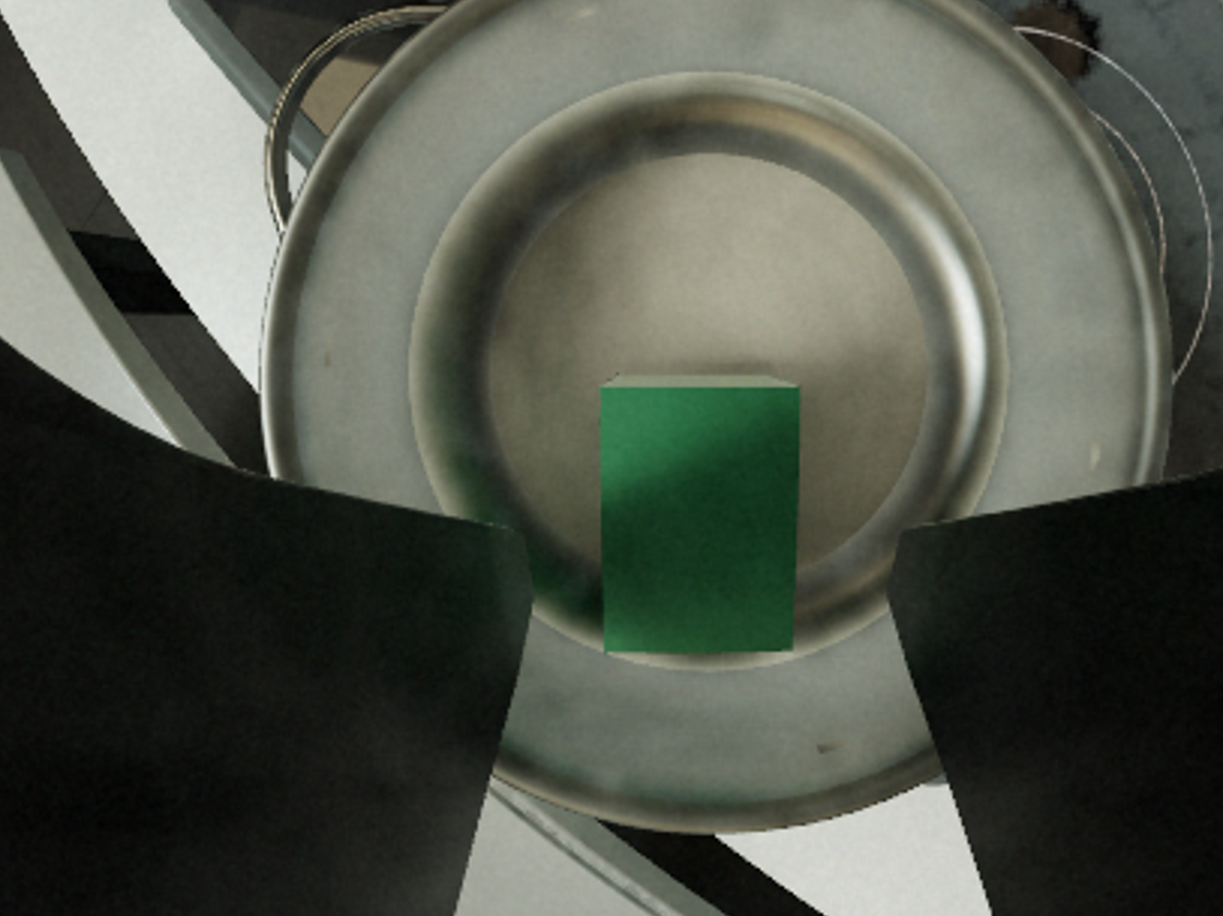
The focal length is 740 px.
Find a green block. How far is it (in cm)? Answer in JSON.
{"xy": [659, 476], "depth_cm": 9.9}
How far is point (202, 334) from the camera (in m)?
0.692
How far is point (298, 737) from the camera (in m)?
0.035
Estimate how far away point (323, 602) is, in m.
0.040
